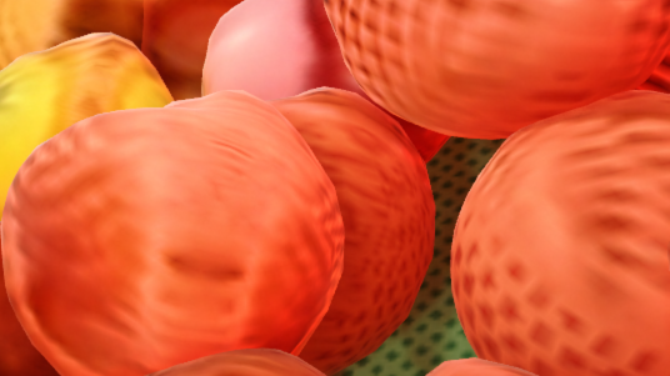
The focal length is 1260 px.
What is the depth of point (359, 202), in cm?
34.1
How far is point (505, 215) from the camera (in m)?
0.317
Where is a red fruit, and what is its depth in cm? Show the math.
Position in the image: (175, 239)
Edge pixels: (2, 256), (340, 212)
Span in the image = sqrt((340 - 2)^2 + (256 - 212)^2) = 341 px
Real span: about 8.6 cm
Distance = focal length * real span / span in the image = 1260 * 8.6 / 341 = 31.8 cm
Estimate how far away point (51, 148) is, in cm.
31.5
